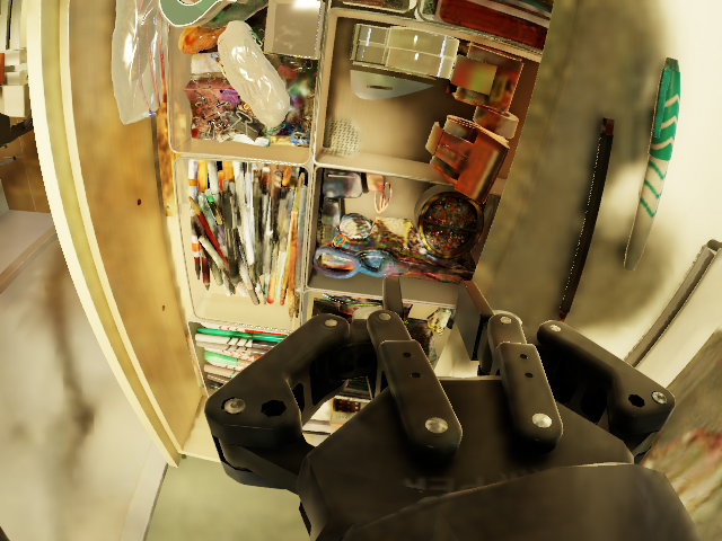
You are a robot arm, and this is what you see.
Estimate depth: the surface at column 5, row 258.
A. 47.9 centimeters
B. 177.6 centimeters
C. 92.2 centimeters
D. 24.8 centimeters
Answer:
C
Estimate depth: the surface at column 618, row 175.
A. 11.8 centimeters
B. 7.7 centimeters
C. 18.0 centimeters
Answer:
C
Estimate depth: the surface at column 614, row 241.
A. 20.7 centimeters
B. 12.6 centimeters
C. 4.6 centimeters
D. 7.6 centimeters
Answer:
A
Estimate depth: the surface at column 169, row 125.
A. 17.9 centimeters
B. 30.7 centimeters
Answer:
B
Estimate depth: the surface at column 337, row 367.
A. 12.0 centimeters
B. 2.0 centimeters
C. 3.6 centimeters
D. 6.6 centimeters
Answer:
A
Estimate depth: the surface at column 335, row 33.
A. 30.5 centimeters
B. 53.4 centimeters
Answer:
A
